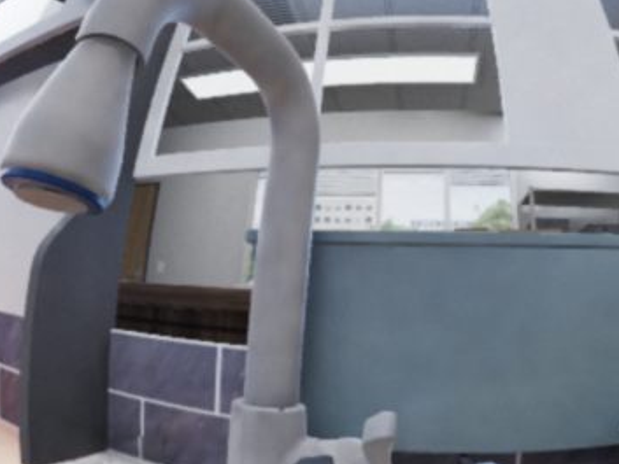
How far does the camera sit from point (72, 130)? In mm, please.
89
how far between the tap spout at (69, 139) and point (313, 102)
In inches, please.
5.2
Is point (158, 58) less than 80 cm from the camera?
Yes
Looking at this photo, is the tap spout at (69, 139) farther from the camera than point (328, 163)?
No
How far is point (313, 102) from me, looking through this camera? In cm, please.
19.9
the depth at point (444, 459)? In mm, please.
204
